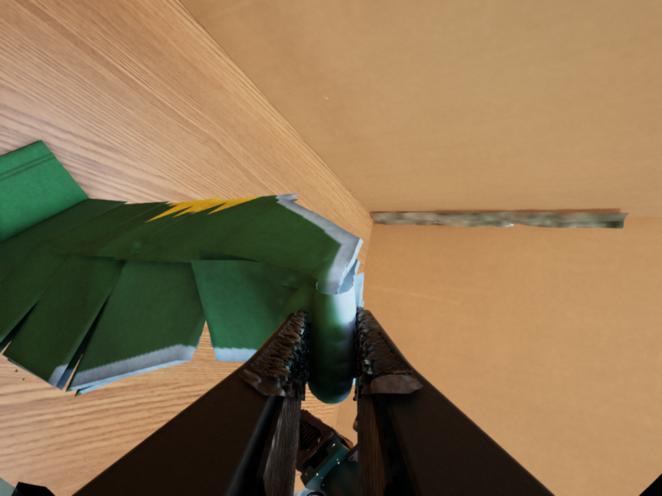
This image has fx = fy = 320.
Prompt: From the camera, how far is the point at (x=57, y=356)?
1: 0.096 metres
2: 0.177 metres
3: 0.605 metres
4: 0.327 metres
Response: 2

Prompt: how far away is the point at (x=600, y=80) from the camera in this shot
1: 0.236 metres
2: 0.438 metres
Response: 2

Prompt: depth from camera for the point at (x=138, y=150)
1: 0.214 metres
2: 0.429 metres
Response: 2

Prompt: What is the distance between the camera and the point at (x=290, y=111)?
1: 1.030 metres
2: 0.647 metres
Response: 2

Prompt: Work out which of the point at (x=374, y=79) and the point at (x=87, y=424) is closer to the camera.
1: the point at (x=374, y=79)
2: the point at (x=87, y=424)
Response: 2

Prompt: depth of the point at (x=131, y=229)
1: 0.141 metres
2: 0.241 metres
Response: 2

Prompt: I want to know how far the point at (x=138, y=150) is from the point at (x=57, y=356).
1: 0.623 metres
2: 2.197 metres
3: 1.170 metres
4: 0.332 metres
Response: 4

